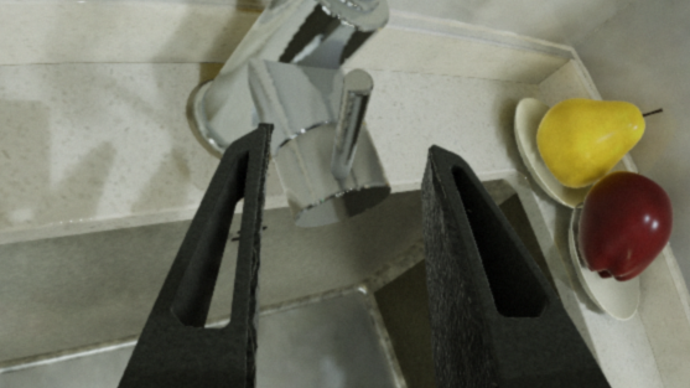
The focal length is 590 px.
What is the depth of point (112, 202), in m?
0.26
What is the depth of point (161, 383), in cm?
6.7
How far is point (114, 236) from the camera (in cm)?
27.8
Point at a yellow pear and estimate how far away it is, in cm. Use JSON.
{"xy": [575, 132], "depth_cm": 40.8}
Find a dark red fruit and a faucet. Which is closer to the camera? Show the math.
Dark red fruit: at (606, 232), depth ≈ 38.4 cm
Faucet: at (318, 186), depth ≈ 22.8 cm
Depths: 22.8 < 38.4
Answer: faucet
